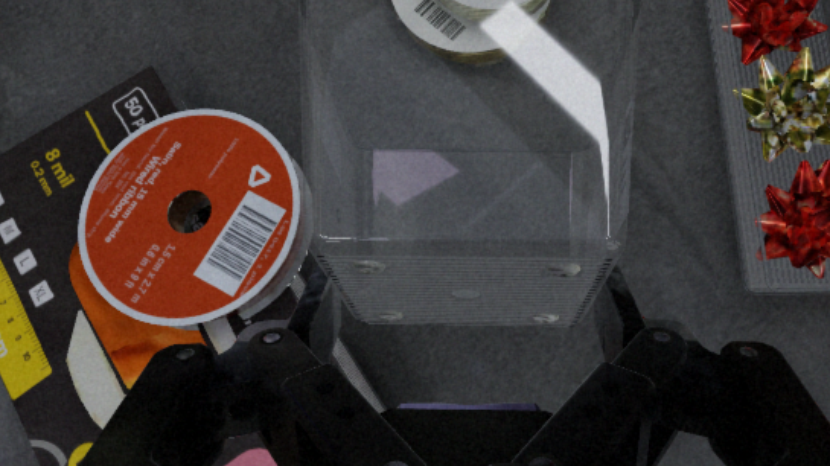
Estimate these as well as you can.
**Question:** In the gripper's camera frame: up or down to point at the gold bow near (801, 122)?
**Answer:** Up.

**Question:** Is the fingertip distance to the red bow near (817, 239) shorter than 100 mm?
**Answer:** No.

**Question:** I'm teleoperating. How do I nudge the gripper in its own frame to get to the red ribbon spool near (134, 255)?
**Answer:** 147 mm left, 27 mm down, 73 mm forward.

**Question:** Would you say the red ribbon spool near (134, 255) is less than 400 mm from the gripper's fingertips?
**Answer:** Yes.

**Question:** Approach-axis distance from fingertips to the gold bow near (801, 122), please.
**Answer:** 157 mm.

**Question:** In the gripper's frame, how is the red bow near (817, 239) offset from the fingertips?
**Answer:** 186 mm right, 46 mm down, 129 mm forward.

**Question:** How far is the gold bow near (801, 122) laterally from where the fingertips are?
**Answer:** 182 mm right.

